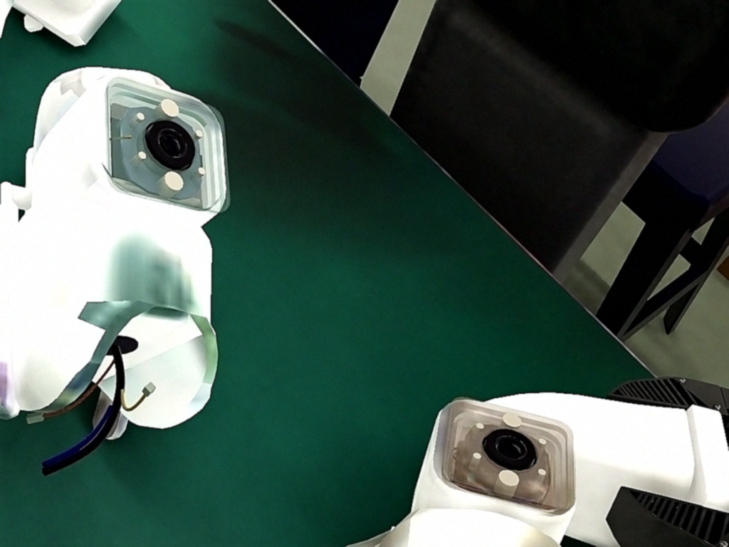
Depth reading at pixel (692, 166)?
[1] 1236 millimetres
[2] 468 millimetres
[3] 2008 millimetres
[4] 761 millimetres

1

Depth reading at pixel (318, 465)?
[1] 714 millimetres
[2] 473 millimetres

2

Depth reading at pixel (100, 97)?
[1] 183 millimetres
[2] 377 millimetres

2

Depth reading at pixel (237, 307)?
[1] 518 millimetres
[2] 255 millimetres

1

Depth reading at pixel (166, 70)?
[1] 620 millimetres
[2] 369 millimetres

1

